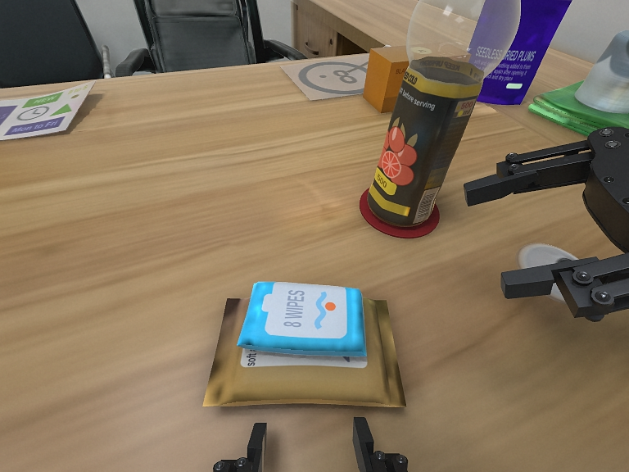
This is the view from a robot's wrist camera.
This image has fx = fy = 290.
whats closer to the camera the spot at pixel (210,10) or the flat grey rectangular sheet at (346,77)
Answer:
flat grey rectangular sheet at (346,77)
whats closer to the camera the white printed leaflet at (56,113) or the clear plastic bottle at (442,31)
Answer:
clear plastic bottle
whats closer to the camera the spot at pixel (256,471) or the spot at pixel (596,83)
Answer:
spot at pixel (256,471)
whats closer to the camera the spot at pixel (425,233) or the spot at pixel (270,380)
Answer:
spot at pixel (270,380)
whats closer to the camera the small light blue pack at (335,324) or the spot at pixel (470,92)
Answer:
small light blue pack at (335,324)
